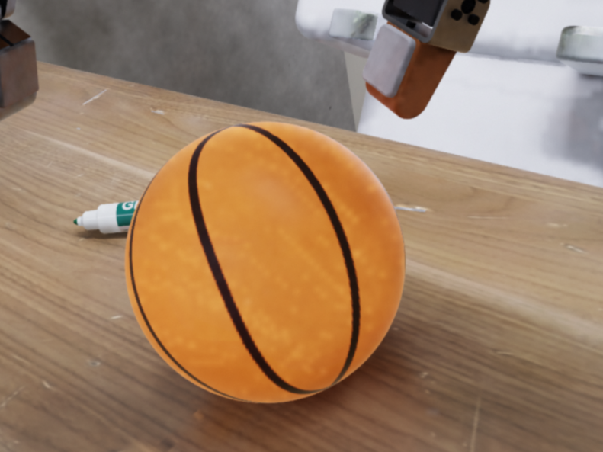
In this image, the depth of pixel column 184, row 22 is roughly 1.44 meters.
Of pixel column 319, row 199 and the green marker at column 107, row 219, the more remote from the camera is the green marker at column 107, row 219.
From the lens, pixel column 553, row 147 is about 0.75 meters away.
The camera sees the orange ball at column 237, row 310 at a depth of 0.29 meters.
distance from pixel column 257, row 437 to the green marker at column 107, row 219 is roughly 0.20 meters
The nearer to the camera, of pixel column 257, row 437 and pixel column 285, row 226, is pixel column 285, row 226.
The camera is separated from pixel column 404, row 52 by 0.31 meters.
